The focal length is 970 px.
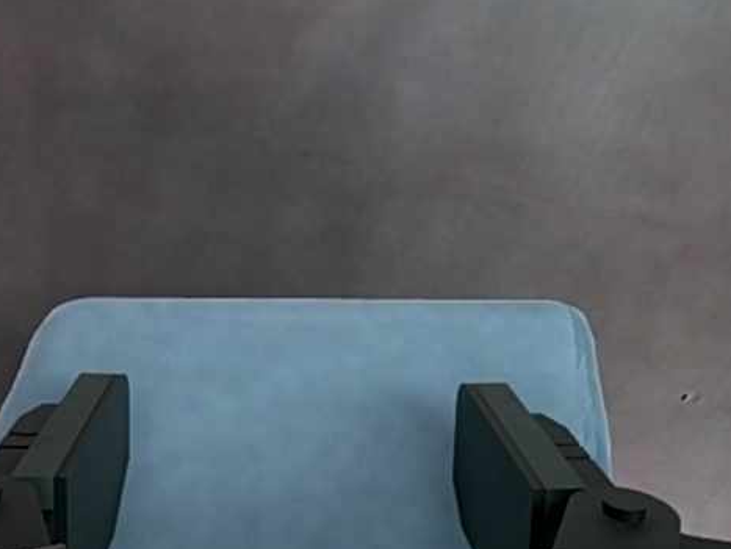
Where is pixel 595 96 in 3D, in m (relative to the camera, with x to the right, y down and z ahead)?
(0.054, -0.042, 0.227)

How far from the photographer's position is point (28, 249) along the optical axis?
0.25 metres

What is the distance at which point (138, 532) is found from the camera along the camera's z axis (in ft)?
0.48

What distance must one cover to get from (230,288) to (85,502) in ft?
0.46

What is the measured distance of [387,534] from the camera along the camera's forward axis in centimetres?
15.1

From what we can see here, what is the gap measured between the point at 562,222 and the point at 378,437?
11.1 cm

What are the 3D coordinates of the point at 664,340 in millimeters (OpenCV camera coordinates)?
(86, 18, 287)

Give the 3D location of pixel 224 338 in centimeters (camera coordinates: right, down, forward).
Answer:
(-2.5, 1.1, 17.4)

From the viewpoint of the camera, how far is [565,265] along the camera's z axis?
0.867 ft

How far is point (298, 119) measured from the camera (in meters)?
0.23

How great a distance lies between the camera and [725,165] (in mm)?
243

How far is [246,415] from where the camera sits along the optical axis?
0.536 ft

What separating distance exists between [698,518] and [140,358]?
0.807 ft

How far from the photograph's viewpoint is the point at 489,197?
0.25 meters

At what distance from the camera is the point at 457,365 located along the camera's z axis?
6.84 inches

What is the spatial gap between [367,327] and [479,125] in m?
0.07
